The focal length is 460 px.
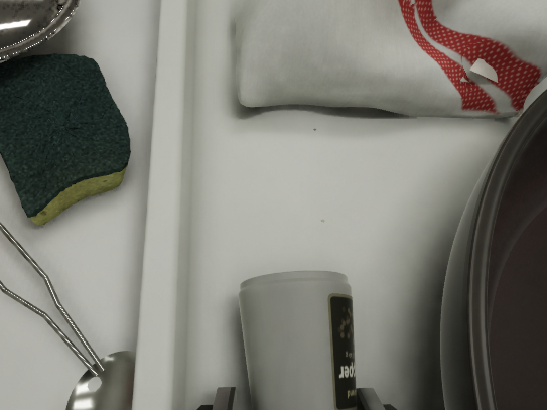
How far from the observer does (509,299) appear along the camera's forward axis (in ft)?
0.689

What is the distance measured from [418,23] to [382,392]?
0.170 m

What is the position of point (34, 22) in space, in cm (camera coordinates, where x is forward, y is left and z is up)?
(19.1, 10.0, 7.6)

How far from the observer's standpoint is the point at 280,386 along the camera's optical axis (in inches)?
5.78

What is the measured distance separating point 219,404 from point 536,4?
228mm

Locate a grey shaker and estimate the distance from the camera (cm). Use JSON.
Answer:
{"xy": [303, 375], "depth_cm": 14.6}

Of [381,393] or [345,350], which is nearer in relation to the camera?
[345,350]

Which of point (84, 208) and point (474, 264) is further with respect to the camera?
point (84, 208)

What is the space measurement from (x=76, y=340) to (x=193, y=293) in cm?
4.9

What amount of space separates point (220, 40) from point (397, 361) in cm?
17.7

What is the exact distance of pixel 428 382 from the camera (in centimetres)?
19.2

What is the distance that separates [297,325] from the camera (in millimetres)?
150

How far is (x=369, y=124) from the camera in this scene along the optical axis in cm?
23.8

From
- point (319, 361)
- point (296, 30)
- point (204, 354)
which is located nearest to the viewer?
point (319, 361)

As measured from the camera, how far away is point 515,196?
224 mm

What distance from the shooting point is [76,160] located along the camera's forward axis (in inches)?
7.31

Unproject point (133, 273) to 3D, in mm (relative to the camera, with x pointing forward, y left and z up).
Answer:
(189, 59, -29)

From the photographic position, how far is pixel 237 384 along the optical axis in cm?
17.6

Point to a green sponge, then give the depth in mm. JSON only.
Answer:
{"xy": [61, 140], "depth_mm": 189}
